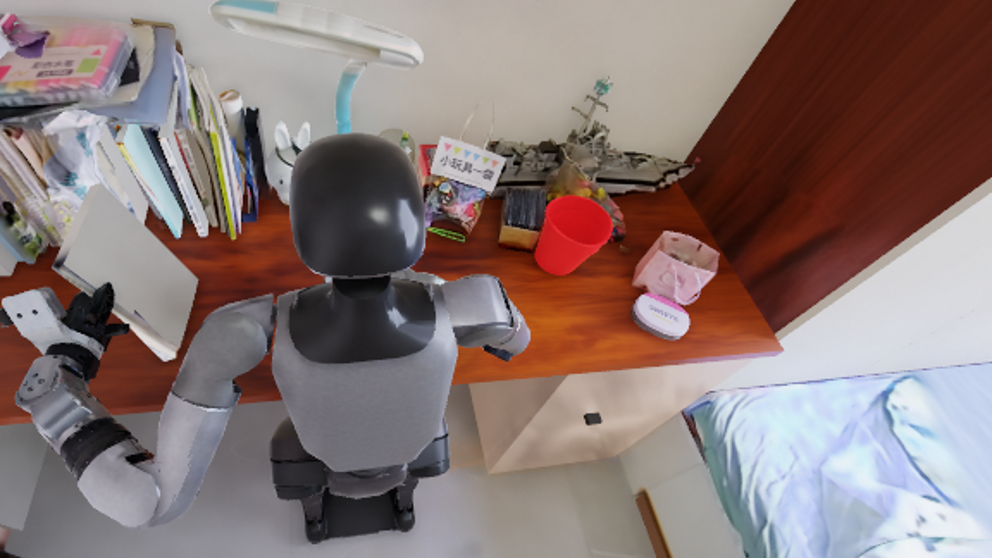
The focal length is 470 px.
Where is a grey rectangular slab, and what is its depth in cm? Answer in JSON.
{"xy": [164, 279], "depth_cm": 80.0}
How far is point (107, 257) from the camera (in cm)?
69.1
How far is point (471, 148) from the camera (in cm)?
100.5
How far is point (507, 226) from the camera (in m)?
1.011
